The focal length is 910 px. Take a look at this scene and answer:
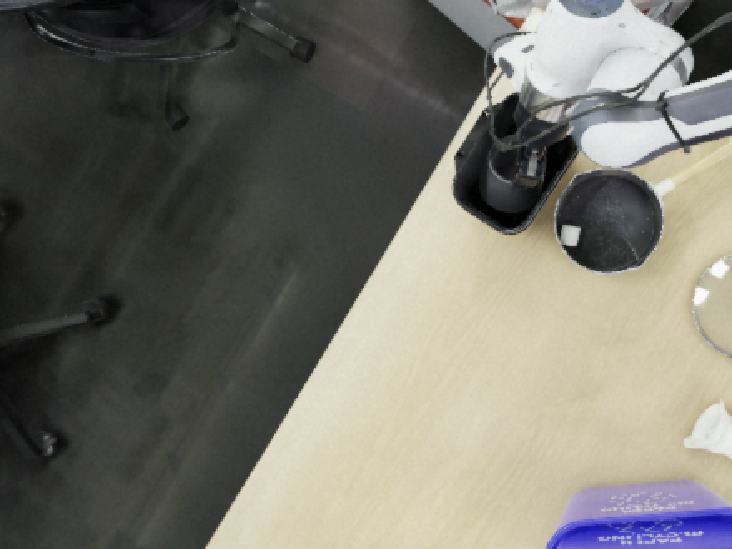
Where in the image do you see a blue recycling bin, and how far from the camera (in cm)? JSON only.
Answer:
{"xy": [656, 504], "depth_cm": 125.4}

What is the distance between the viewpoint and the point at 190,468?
240.1 centimetres

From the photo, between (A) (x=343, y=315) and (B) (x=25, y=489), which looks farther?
(B) (x=25, y=489)

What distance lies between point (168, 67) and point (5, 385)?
99.9 cm

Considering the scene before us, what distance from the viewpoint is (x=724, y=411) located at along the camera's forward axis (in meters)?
1.368

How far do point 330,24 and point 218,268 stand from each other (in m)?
0.702

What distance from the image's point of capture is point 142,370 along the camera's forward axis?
2.433 metres

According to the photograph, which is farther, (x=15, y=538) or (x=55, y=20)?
(x=15, y=538)

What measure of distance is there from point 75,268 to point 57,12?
2.718ft

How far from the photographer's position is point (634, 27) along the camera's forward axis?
0.987 metres

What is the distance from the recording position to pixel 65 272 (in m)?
2.483

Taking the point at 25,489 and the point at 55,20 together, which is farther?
the point at 25,489

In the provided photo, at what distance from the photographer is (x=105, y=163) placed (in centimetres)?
246.3

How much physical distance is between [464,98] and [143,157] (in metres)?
0.875

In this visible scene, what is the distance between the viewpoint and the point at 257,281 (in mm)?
2369

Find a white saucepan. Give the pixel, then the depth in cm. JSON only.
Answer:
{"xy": [628, 235], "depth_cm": 145.5}

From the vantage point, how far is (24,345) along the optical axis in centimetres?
250.7

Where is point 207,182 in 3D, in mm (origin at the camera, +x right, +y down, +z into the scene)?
(-423, -246, 2401)

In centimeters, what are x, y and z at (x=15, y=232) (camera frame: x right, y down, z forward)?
(-97.8, -11.9, 251.7)
